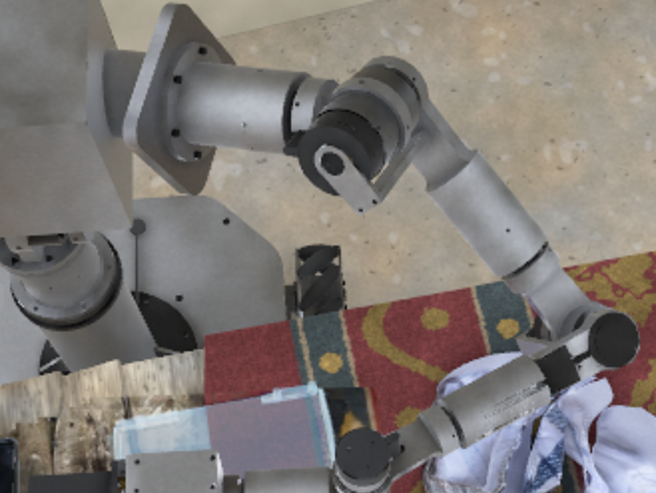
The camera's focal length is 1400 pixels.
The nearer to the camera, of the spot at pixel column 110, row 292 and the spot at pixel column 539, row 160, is the spot at pixel column 110, row 292.
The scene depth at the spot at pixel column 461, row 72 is 274 cm.
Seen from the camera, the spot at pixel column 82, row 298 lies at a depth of 180 cm.
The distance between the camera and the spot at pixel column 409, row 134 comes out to 131 cm.
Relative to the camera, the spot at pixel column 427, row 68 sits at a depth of 275 cm.
